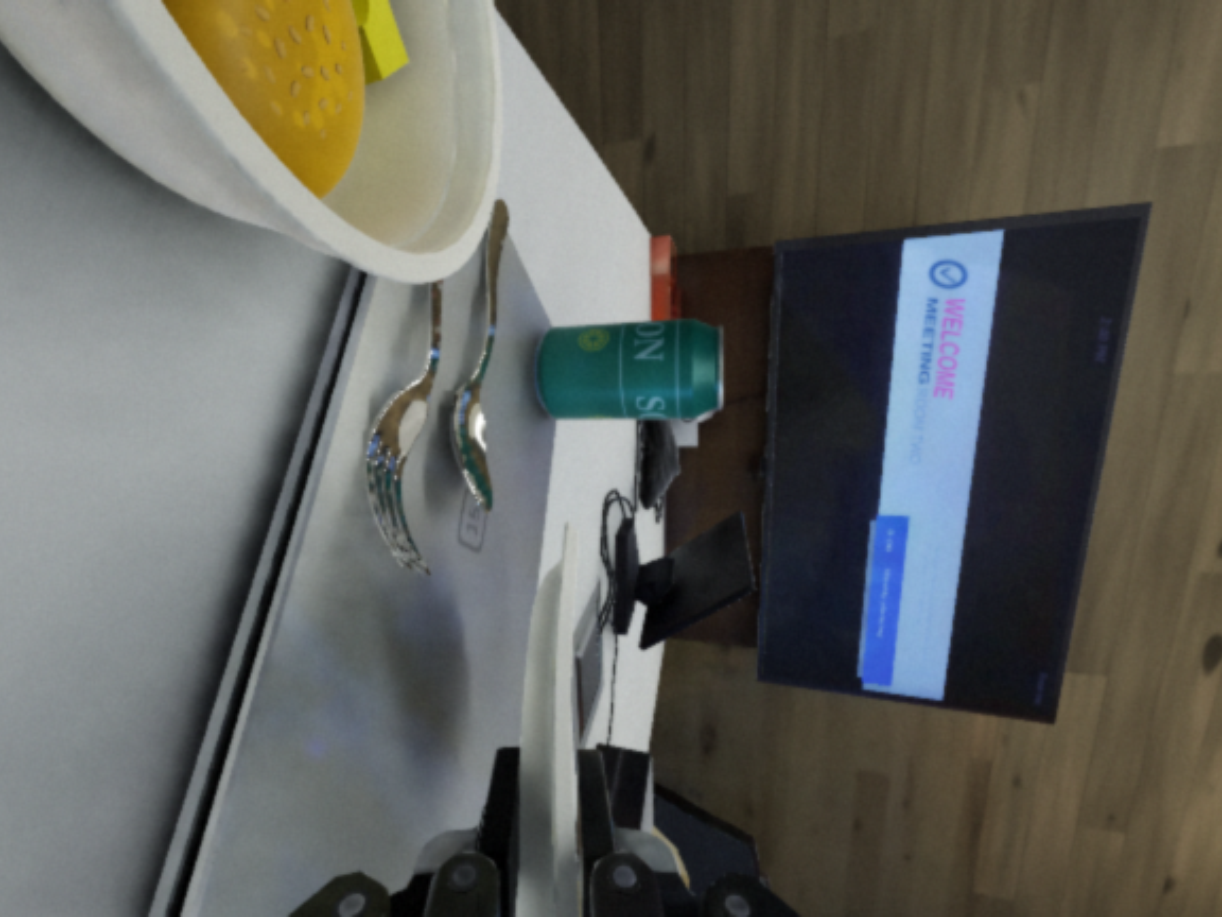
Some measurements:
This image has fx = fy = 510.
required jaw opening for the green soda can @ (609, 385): 2.5 inches
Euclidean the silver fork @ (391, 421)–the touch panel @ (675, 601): 25.0 inches
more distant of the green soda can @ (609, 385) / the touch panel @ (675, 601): the touch panel
